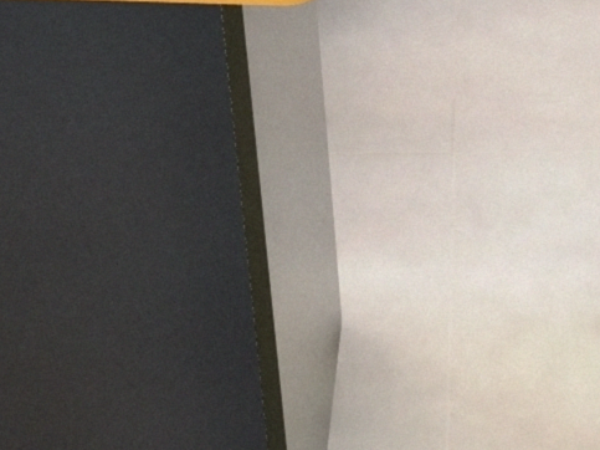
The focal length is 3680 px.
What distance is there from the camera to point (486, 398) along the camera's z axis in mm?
2470

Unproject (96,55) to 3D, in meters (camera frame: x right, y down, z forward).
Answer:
(-0.110, -0.092, 1.986)

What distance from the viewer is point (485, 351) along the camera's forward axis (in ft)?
8.200

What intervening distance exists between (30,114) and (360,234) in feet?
1.947

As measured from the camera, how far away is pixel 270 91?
207.9cm

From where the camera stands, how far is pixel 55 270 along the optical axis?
2.115 m

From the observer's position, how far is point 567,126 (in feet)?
8.669

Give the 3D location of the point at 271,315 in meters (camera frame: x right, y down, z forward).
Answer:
(-0.016, 0.052, 2.123)

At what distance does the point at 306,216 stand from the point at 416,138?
374 mm

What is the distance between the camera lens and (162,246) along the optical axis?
209.2 cm

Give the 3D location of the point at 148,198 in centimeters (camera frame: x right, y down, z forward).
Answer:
(-8.5, -1.5, 206.4)

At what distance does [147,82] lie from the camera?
6.553ft

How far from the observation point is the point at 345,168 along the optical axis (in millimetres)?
2627

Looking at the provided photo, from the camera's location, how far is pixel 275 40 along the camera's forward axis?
2097 mm
